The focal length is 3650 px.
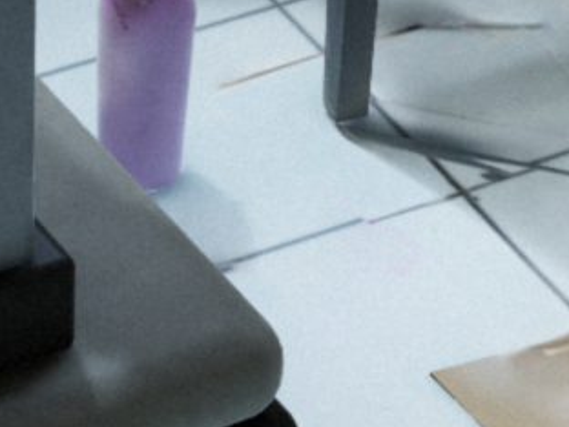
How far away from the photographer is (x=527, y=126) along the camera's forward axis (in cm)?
331.6

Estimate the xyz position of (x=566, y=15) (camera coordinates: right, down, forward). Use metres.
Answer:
(0.267, -0.188, 3.458)

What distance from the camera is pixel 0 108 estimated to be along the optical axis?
257.1 centimetres

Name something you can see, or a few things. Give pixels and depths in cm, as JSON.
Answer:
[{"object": "purple bottle", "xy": [128, 99], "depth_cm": 314.1}]

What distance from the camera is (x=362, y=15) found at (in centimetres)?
322.8

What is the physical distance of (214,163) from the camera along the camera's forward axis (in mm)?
3251

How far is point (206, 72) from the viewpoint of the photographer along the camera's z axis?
11.018 feet

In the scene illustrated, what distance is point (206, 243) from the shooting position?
3160 millimetres

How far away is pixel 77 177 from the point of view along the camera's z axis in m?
2.893

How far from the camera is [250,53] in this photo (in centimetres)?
338.4

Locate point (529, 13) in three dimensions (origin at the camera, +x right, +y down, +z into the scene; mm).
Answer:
(232, -189, 3457)
